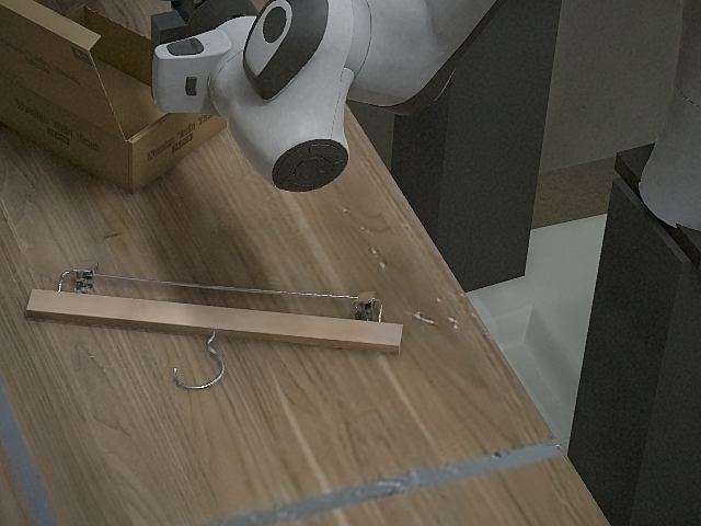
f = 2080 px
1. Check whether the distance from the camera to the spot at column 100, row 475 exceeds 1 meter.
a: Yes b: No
a
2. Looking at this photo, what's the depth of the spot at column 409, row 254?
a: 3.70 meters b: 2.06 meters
b
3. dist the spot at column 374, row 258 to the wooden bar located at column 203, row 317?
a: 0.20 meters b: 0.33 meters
a
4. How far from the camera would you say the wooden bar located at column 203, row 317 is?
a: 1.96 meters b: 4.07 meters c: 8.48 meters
a
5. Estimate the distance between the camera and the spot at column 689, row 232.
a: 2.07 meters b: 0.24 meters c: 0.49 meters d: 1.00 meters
a
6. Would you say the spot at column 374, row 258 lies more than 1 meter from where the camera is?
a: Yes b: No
a
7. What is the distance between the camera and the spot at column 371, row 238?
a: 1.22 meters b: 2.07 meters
b
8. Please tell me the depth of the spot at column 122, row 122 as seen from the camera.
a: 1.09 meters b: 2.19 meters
b
